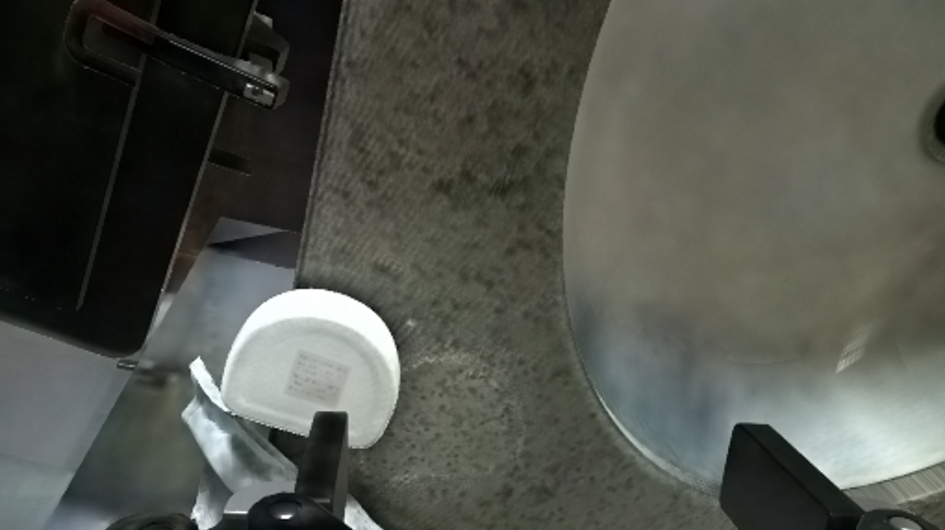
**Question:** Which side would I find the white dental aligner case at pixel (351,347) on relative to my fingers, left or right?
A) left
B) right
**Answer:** A)

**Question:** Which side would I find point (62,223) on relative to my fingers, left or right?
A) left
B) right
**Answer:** A)

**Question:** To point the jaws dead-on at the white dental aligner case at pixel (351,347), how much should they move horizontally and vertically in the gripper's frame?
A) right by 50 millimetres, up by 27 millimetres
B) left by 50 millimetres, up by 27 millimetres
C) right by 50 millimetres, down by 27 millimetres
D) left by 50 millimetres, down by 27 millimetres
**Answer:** D)

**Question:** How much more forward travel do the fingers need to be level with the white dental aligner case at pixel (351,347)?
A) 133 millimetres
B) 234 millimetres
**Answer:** A)

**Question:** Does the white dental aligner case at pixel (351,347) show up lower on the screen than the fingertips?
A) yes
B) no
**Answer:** B)

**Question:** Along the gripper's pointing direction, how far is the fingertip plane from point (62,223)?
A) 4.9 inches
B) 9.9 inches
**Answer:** B)

